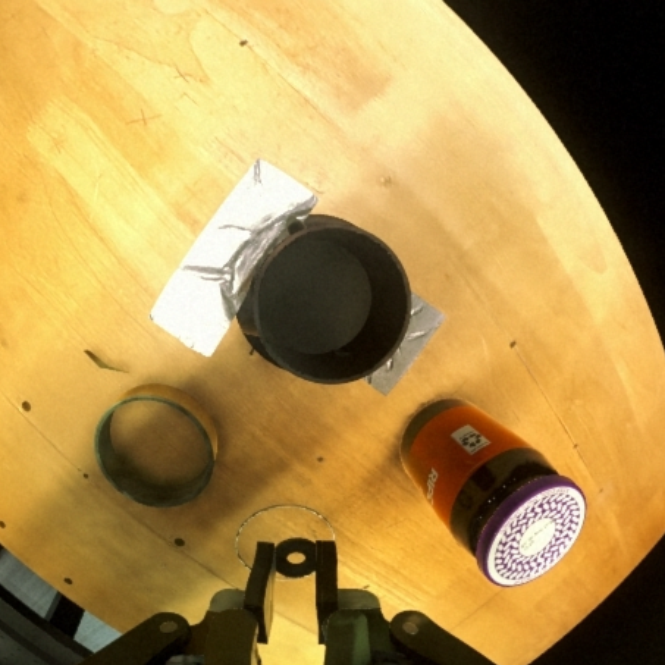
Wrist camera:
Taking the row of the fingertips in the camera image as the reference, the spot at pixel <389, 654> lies below it.
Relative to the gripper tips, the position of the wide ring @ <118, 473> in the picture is higher.
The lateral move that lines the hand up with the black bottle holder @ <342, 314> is 2.7 cm to the right.
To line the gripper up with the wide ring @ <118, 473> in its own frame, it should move 12.9 cm to the left and 2.7 cm down.
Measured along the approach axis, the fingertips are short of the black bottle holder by 13.7 cm.
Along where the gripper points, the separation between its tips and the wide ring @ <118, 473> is 11.3 cm.
